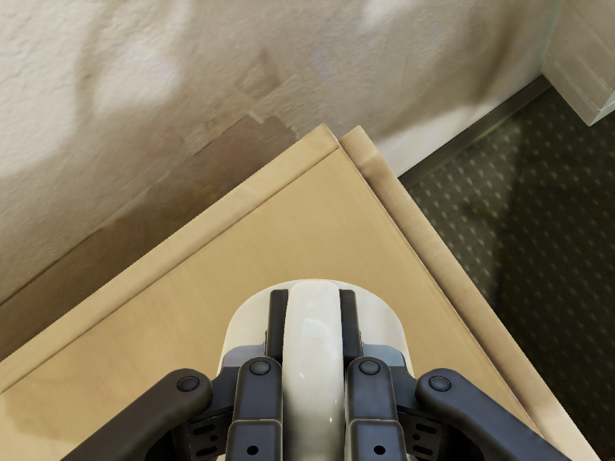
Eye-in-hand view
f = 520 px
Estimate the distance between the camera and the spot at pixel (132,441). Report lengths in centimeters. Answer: 11.7 centimetres
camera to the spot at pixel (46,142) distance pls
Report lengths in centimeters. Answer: 35.2 centimetres
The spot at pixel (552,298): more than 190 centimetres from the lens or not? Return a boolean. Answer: False
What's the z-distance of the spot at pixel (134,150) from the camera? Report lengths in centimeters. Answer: 41.6 centimetres
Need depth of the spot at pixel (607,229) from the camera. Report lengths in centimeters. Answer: 92.7 centimetres
